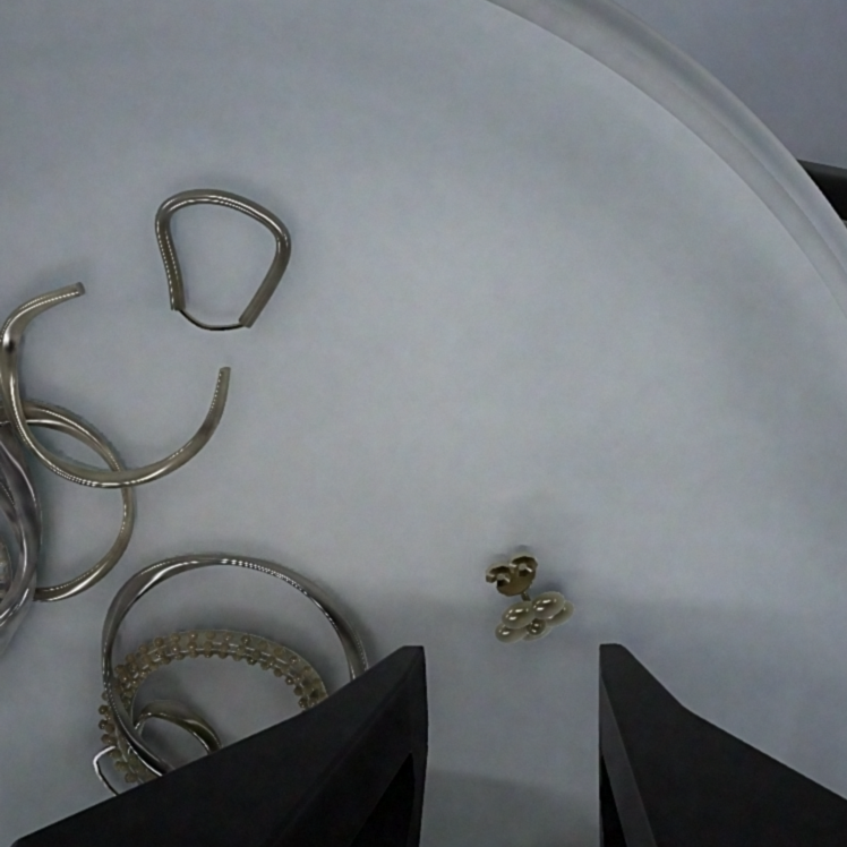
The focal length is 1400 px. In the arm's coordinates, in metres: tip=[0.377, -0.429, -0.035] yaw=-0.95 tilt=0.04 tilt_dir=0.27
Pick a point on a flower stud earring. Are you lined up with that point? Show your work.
Flower stud earring: at (507, 574)
Spot straight below the gripper: (518, 590)
Error right in the picture ≈ -0.001 m
Error up in the picture ≈ 0.003 m
Picture right, in the arm's axes = (cos(yaw), sin(yaw)) = (cos(-0.95), sin(-0.95)) = (0.582, -0.813)
Picture up, in the arm's axes = (-sin(yaw), cos(yaw)) = (0.813, 0.582)
Move = error right × picture right + error up × picture up = -0.001 × (0.582, -0.813) + 0.003 × (0.813, 0.582) = (0.002, 0.003) m
New position = tip + move = (0.377, -0.429) + (0.002, 0.003) = (0.379, -0.426) m
Distance to move = √(0.002² + 0.003²) = 0.004 m
Lined up (within 0.02 m)? 0.004 < 0.02, so yes
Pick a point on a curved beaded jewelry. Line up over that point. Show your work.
Curved beaded jewelry: at (274, 659)
Spot straight below the gripper: (518, 590)
Error right in the picture ≈ -0.036 m
Error up in the picture ≈ -0.012 m
Picture right, in the arm's axes = (cos(yaw), sin(yaw)) = (cos(-0.95), sin(-0.95)) = (0.582, -0.813)
Picture up, in the arm's axes = (-sin(yaw), cos(yaw)) = (0.813, 0.582)
Move = error right × picture right + error up × picture up = -0.036 × (0.582, -0.813) + (-0.012) × (0.813, 0.582) = (-0.031, 0.022) m
New position = tip + move = (0.377, -0.429) + (-0.031, 0.022) = (0.346, -0.407) m
Distance to move = √((-0.031)² + 0.022²) = 0.038 m
Lined up before moving (within 0.02 m)? 0.038 ≥ 0.02, so no
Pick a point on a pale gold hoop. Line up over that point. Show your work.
Pale gold hoop: at (135, 478)
Spot straight below the gripper: (518, 590)
Error right in the picture ≈ -0.053 m
Error up in the picture ≈ 0.017 m
Picture right, in the arm's axes = (cos(yaw), sin(yaw)) = (cos(-0.95), sin(-0.95)) = (0.582, -0.813)
Picture up, in the arm's axes = (-sin(yaw), cos(yaw)) = (0.813, 0.582)
Move = error right × picture right + error up × picture up = -0.053 × (0.582, -0.813) + 0.017 × (0.813, 0.582) = (-0.017, 0.053) m
New position = tip + move = (0.377, -0.429) + (-0.017, 0.053) = (0.360, -0.376) m
Distance to move = √((-0.017)² + 0.053²) = 0.056 m
Lined up before moving (within 0.02 m)? 0.056 ≥ 0.02, so no
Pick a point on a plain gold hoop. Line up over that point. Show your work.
Plain gold hoop: at (71, 590)
Spot straight below the gripper: (518, 590)
Error right in the picture ≈ -0.064 m
Error up in the picture ≈ -0.001 m
Picture right, in the arm's axes = (cos(yaw), sin(yaw)) = (cos(-0.95), sin(-0.95)) = (0.582, -0.813)
Picture up, in the arm's axes = (-sin(yaw), cos(yaw)) = (0.813, 0.582)
Move = error right × picture right + error up × picture up = -0.064 × (0.582, -0.813) + (-0.001) × (0.813, 0.582) = (-0.038, 0.051) m
New position = tip + move = (0.377, -0.429) + (-0.038, 0.051) = (0.339, -0.378) m
Distance to move = √((-0.038)² + 0.051²) = 0.064 m
Lined up before moving (within 0.02 m)? 0.064 ≥ 0.02, so no
